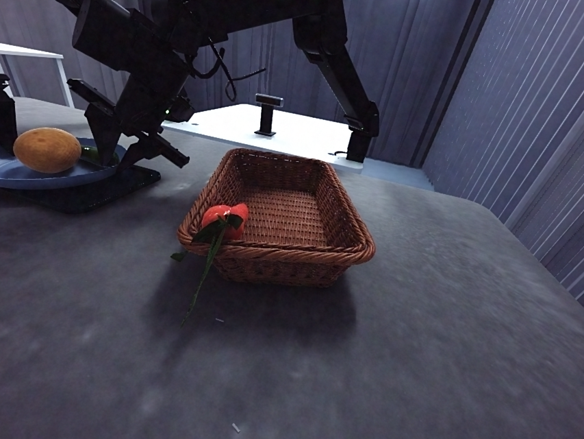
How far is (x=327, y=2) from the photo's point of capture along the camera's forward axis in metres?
0.396

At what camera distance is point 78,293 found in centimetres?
23.1

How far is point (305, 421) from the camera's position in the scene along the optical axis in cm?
17.1

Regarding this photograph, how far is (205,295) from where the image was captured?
0.815ft

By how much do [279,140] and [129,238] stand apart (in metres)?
0.592

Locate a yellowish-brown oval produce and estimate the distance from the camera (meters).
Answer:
(65, 150), 0.374 meters

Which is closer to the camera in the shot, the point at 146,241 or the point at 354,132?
the point at 146,241

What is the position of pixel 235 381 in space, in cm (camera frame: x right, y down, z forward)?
(-4.2, 12.1, 18.6)

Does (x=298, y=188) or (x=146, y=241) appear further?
(x=298, y=188)

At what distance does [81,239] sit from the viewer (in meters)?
0.290

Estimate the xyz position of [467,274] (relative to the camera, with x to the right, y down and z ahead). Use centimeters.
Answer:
(24.6, 7.5, 34.0)

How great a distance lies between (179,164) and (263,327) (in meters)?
0.291

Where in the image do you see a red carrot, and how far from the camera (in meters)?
(231, 219), 0.223 meters

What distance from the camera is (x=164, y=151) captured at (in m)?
0.382

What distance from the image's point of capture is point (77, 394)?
167 millimetres

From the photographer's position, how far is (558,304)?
313mm

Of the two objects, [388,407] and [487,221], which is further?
[487,221]

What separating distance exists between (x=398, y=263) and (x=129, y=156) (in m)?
0.416

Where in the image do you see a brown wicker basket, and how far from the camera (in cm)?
(269,221), 35.6 cm

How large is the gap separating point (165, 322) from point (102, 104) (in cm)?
32.8
